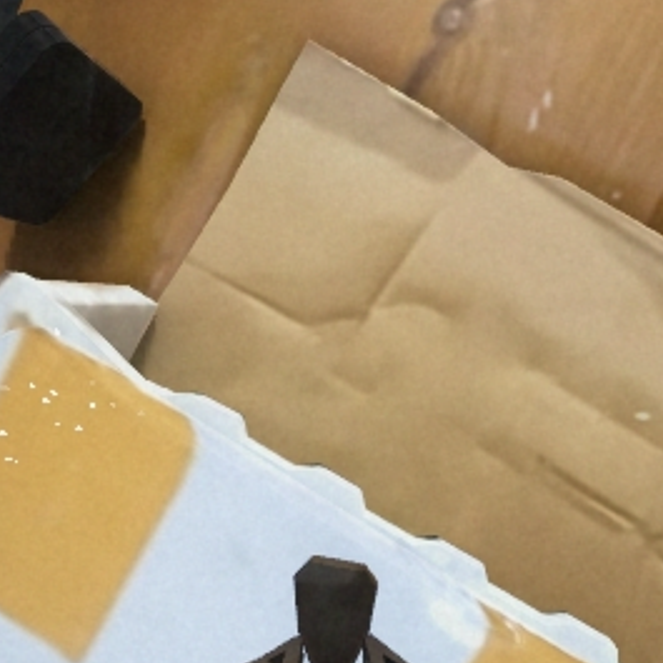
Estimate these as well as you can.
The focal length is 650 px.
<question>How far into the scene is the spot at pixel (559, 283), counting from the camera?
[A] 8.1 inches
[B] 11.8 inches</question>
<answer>[A] 8.1 inches</answer>
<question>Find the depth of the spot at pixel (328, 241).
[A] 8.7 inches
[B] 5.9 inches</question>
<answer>[A] 8.7 inches</answer>
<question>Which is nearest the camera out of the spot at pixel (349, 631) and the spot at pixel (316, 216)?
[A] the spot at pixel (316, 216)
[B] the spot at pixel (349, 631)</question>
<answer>[B] the spot at pixel (349, 631)</answer>
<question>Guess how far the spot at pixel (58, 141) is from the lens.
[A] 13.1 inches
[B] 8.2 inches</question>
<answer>[B] 8.2 inches</answer>
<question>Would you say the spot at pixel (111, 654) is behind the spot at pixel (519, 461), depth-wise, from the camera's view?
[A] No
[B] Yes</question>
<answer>[A] No</answer>
